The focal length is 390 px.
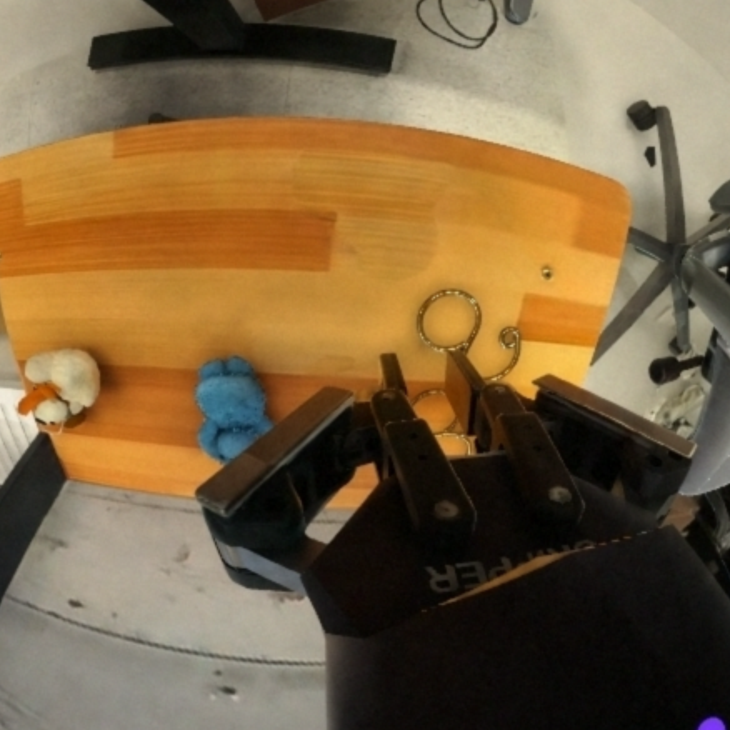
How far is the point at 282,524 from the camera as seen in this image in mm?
75

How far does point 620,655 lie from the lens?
0.080ft

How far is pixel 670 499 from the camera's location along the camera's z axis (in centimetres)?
8.3

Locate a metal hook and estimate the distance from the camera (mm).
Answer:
[449, 292], 198 mm

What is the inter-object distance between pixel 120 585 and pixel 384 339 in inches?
8.92

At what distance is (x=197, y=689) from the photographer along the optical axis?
141 mm

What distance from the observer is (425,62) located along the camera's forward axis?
58.1cm

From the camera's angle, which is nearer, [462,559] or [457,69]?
[462,559]

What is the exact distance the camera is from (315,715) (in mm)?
140

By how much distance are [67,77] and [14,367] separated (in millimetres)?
744

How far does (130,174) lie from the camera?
157 millimetres

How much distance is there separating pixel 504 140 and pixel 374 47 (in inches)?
12.34

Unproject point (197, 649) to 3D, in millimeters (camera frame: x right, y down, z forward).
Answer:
(-93, 158, 162)

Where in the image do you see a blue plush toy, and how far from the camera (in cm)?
(220, 394), 19.3 cm

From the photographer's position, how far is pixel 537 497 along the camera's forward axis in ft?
0.24

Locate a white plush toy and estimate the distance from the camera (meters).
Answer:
[60, 380], 0.173 meters

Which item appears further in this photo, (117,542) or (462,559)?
(117,542)

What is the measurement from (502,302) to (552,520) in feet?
0.52

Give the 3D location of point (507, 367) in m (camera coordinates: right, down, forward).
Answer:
(0.086, 0.001, 0.224)

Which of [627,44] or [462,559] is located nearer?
[462,559]
